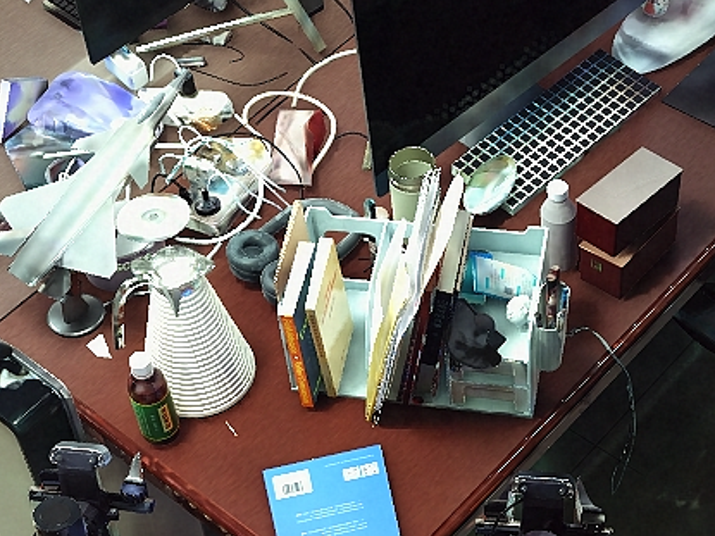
**Question:** Give the depth of the flat keyboard located at (528, 137) relative to the camera. Reply in plain English.
**Answer:** The distance between the lens and the flat keyboard located at (528, 137) is 2.78 meters.

**Question:** what is distance between the spot at pixel (347, 385) and the spot at pixel (300, 457)
Reply in plain English.
**Answer:** The vector from the spot at pixel (347, 385) to the spot at pixel (300, 457) has a length of 0.14 meters.

**Question:** Give the 3D distance separating the flat keyboard located at (528, 137) and the grey model airplane located at (83, 235). Reply in plain English.
**Answer:** The distance from the flat keyboard located at (528, 137) to the grey model airplane located at (83, 235) is 0.76 meters.

**Question:** What is the distance between the camera and the spot at pixel (426, 12)? Reply in plain English.
**Answer:** Along the camera's viewing axis, the spot at pixel (426, 12) is 2.49 meters out.

**Question:** How far from the blue book located at (347, 490) is the dark red box located at (595, 268)? Reply in plain English.
**Answer:** The dark red box located at (595, 268) and the blue book located at (347, 490) are 0.52 meters apart.

**Question:** Please give distance of the spot at pixel (600, 33) from the spot at pixel (24, 323). Reply in plain English.
**Answer:** The spot at pixel (24, 323) lies at a distance from the spot at pixel (600, 33) of about 1.07 meters.

**Question:** How far away does the dark red box located at (595, 268) sit from the point where this was shot? Reply in plain English.
**Answer:** The camera sees the dark red box located at (595, 268) at a depth of 2.56 meters.

**Question:** Is the spot at pixel (600, 33) nearer to the camera than the spot at pixel (300, 457), or the other way round? Reply in plain English.
**Answer:** Comparing the spot at pixel (300, 457) with the spot at pixel (600, 33), the nearer to the camera is the spot at pixel (300, 457).

